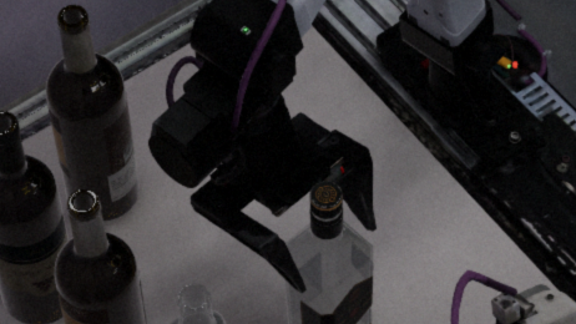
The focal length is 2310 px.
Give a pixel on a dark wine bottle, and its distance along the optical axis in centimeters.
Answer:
(105, 142), 219.6 centimeters

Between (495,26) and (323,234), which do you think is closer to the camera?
(323,234)

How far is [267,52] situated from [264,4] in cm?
4.1

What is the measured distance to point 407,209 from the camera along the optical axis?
7.572ft

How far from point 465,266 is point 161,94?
1.225ft

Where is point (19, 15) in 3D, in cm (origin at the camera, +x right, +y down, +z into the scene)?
(-27.5, -15.0, 237.0)

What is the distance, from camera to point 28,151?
236.2 centimetres

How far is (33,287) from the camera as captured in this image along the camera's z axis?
218.1 cm

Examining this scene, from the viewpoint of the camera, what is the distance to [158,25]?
8.150 feet

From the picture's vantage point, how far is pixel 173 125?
1920 millimetres

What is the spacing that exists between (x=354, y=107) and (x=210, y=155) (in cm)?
46.9

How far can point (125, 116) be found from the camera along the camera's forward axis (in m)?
2.198

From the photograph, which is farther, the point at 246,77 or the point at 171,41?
the point at 171,41

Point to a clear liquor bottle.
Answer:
[344, 277]

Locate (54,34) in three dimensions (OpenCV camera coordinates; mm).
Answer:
(-245, -134, 2430)

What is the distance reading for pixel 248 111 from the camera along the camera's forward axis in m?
1.960

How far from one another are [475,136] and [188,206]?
0.296 m

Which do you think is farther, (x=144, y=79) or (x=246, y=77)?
(x=144, y=79)

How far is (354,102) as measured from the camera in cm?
238.4
